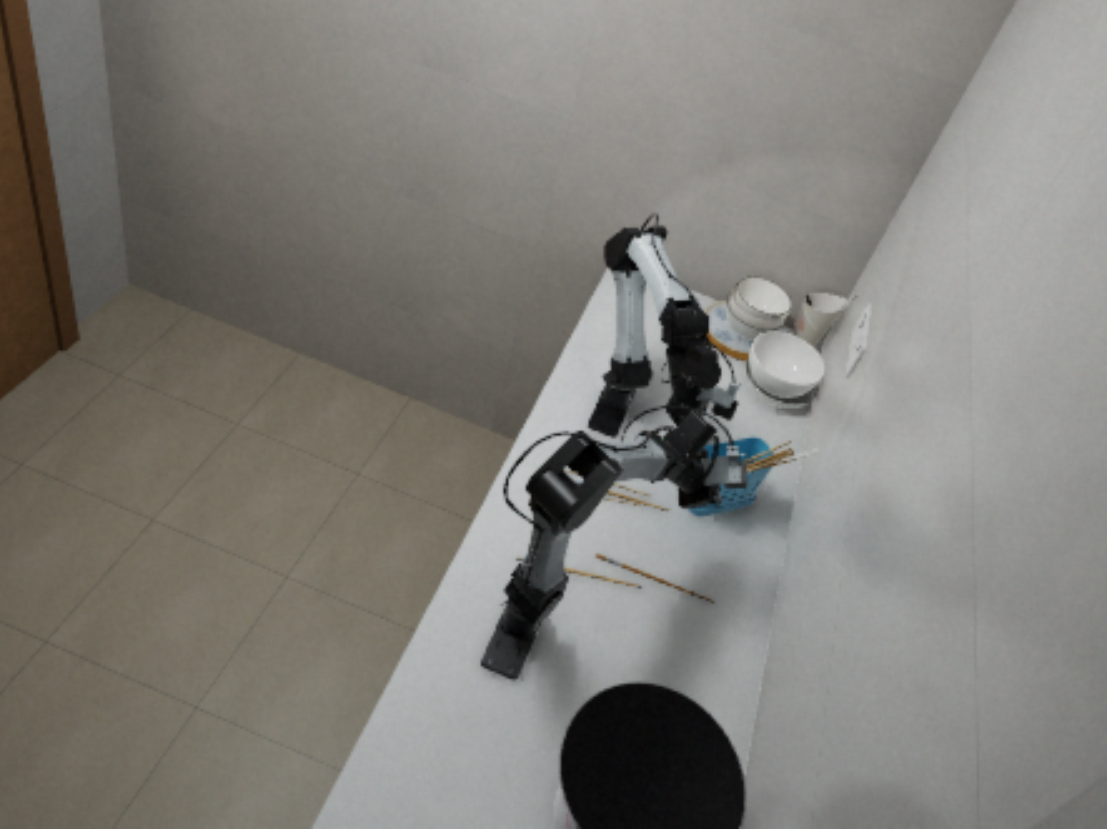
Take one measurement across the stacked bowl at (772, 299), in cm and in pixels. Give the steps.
True span ≈ 14.4 cm
Edges: (736, 290), (791, 308)
Span in pixels = √((791 − 736)² + (308 − 290)²) = 58 px
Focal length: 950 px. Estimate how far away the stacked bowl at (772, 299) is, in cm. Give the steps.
Depth = focal length × true span ÷ span in pixels = 950 × 14.4 ÷ 58 = 235.9 cm
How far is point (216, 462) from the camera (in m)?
2.76
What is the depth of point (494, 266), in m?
2.69
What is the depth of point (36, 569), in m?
2.40
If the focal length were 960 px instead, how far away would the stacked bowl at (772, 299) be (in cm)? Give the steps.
Depth = focal length × true span ÷ span in pixels = 960 × 14.4 ÷ 58 = 238.3 cm
